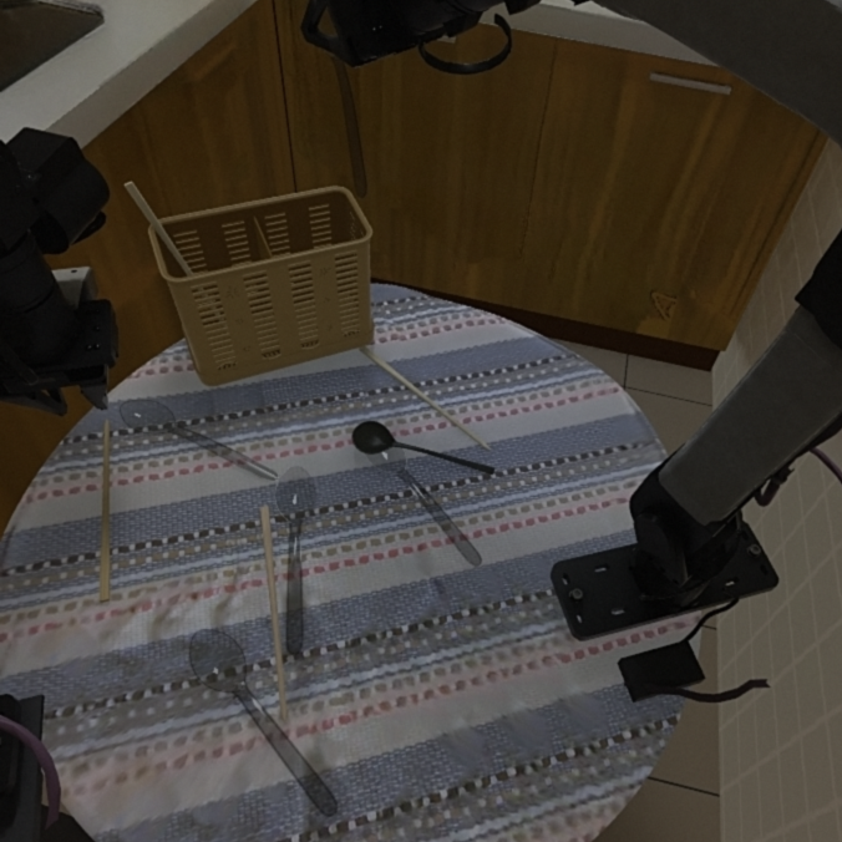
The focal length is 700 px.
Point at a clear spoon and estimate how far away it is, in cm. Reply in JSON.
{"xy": [212, 655], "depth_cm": 57.7}
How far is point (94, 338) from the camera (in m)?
0.563
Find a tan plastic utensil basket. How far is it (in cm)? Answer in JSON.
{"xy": [293, 328], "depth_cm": 73.2}
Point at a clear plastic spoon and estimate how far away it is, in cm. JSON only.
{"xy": [288, 501], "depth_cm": 67.0}
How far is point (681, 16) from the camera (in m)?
0.335
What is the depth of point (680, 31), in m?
0.339
